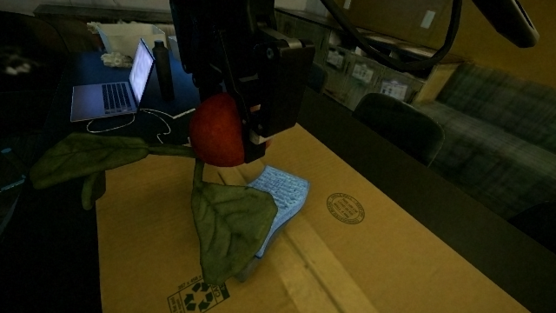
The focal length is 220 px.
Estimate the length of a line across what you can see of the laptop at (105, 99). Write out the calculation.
Real span ≈ 35.2 cm
Opposite edges: (73, 123), (153, 65)
Apparent span = √((153 − 73)² + (123 − 65)²) = 99 px
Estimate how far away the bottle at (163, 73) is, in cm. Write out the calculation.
Real span ≈ 24.5 cm
Opposite edges: (158, 40), (168, 100)
Apparent span = √((168 − 158)² + (100 − 40)²) = 61 px
Distance from the camera = focal length × real span / apparent span = 220 × 24.5 / 61 = 88.4 cm
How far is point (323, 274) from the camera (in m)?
0.230
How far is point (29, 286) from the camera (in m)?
0.403
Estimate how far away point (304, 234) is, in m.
0.264
